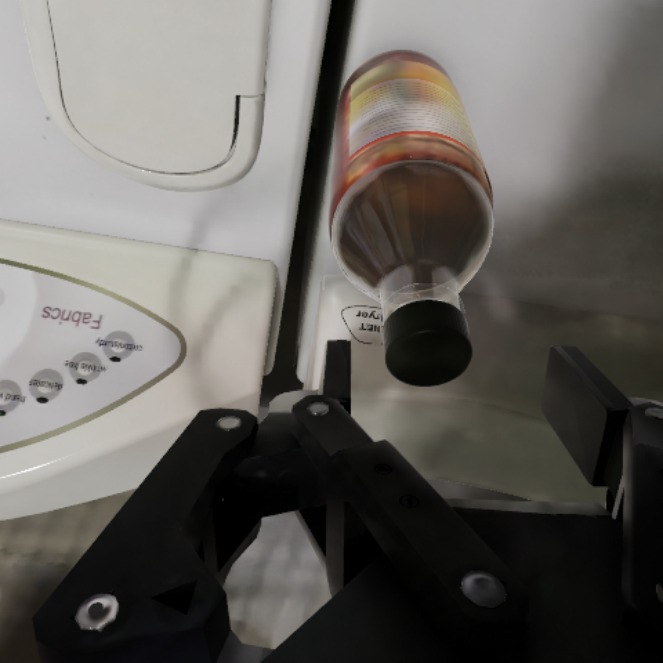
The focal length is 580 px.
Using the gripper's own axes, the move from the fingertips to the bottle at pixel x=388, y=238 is 1.4 cm to the left, 2.6 cm up and 5.2 cm forward.
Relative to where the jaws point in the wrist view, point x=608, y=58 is 9.1 cm up.
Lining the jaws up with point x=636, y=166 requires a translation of 14.5 cm to the right and 3.4 cm up.
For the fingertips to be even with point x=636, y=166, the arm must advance 20.5 cm.
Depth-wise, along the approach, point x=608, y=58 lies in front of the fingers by 18.2 cm.
